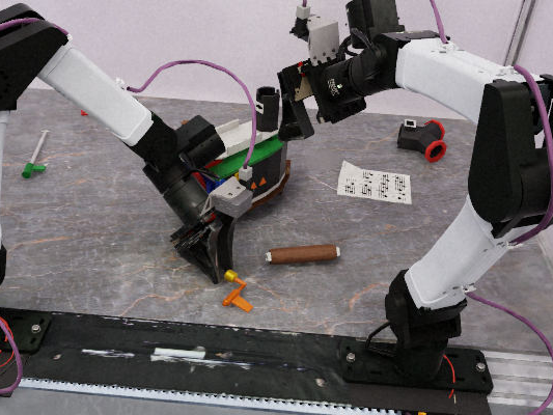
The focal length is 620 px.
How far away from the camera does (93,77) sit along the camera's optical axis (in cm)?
74.6

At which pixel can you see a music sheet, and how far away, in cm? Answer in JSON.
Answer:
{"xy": [355, 183], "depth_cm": 121.7}

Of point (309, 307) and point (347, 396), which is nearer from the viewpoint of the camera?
point (347, 396)

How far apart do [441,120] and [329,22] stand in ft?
2.144

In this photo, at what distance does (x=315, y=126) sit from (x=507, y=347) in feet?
2.205

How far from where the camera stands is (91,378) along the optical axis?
0.801 m

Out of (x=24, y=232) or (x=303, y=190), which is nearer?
(x=24, y=232)

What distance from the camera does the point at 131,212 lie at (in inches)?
43.17

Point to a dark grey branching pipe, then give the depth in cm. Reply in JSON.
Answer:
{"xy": [419, 136], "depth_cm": 130.6}

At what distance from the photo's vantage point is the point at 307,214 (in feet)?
3.701

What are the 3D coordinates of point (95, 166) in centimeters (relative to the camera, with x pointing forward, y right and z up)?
(120.6, -35.5, 8.1)

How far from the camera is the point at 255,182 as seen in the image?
1065 mm

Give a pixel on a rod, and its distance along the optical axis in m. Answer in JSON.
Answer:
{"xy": [25, 173], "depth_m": 1.149}

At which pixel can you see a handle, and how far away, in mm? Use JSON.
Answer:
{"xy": [294, 254], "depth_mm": 998}

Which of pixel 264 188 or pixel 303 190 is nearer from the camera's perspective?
pixel 264 188

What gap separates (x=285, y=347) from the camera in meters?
0.868

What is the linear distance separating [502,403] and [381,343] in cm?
17.1

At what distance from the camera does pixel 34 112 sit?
1.363 meters

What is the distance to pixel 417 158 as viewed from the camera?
131.4 cm

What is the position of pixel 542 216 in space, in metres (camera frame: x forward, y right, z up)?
(0.605, 0.255, -0.008)

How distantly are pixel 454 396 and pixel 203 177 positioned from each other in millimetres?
504
